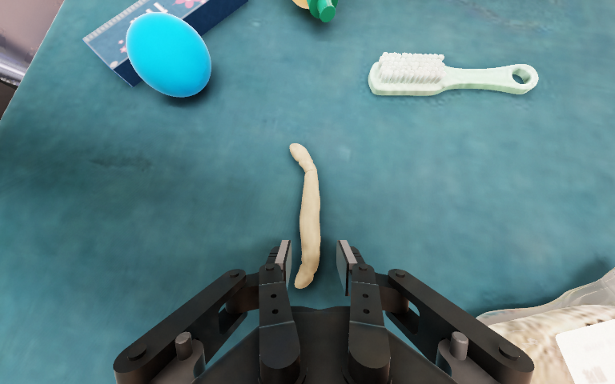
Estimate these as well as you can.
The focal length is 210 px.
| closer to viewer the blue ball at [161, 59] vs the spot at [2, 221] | the blue ball at [161, 59] |
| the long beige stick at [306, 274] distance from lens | 17 centimetres |
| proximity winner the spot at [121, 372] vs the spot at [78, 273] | the spot at [121, 372] |
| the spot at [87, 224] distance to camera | 19 centimetres |
